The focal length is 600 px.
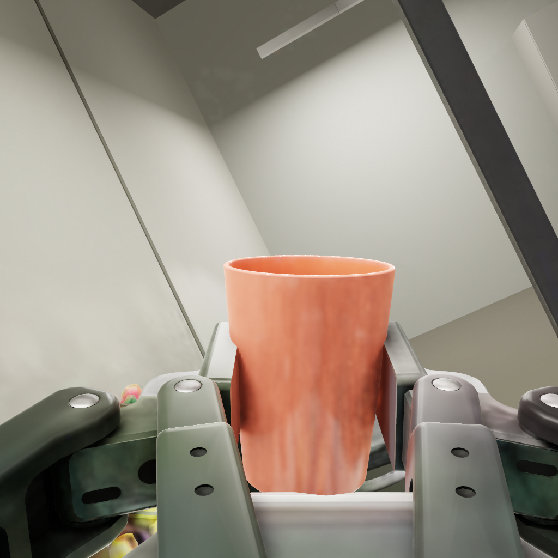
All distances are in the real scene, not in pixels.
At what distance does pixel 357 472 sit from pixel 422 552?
77 millimetres

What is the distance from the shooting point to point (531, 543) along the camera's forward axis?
10.8 centimetres

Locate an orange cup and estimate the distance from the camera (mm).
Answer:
[313, 440], 133 mm

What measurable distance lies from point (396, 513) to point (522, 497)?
0.129ft

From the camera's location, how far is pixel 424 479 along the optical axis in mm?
78

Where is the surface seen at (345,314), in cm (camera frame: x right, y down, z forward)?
(1.4, 0.7, 12.7)

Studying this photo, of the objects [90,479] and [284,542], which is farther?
[90,479]

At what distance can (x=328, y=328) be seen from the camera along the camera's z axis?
12.7 cm

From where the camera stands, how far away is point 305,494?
0.086 metres

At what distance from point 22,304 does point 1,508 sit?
6.074ft

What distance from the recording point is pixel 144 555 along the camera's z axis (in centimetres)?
7.3

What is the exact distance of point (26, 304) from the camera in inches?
71.21

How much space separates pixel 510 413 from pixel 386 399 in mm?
29

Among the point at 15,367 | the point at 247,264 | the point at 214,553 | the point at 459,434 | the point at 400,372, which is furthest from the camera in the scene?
the point at 15,367

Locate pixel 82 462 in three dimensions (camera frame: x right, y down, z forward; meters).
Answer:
(-0.034, 0.032, 0.104)

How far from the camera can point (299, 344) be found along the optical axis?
12.8 cm

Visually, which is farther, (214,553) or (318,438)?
(318,438)

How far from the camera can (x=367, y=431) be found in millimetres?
140
